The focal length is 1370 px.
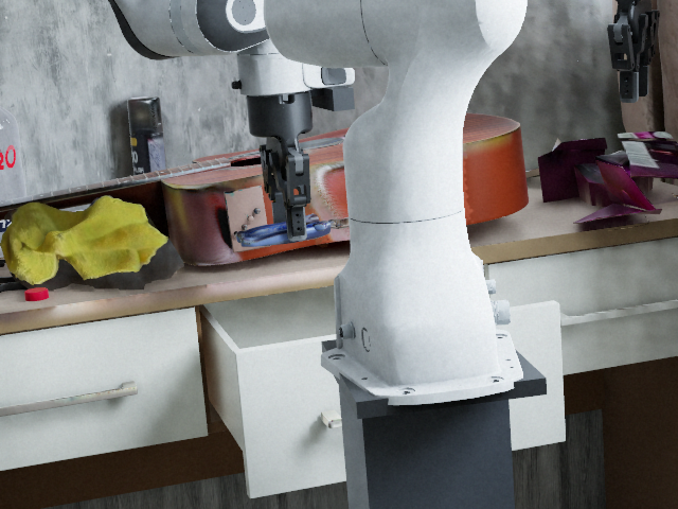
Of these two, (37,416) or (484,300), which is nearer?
(484,300)

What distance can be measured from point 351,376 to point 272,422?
12.44 inches

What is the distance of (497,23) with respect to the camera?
1.181 m

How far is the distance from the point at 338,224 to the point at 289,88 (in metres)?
0.181

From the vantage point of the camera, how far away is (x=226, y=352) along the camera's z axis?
1.679 metres

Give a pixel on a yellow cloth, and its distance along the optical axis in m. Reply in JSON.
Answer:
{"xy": [116, 247], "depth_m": 1.769}

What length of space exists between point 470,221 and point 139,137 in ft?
1.879

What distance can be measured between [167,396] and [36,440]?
0.171m

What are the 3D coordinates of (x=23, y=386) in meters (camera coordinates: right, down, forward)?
(-0.388, 0.163, 1.689)

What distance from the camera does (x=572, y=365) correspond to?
189.4 centimetres

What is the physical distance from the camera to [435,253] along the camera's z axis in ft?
4.100

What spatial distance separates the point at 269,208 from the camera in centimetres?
176.7

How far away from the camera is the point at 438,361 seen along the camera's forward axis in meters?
1.197

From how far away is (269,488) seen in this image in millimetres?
1552

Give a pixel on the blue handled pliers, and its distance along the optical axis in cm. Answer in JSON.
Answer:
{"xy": [270, 230], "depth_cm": 163.6}

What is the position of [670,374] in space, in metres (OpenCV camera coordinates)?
(0.520, 0.189, 2.154)

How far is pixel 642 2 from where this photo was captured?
1662 mm

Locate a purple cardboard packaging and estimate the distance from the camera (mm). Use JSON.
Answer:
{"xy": [632, 170], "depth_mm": 1981}

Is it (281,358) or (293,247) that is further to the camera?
(293,247)
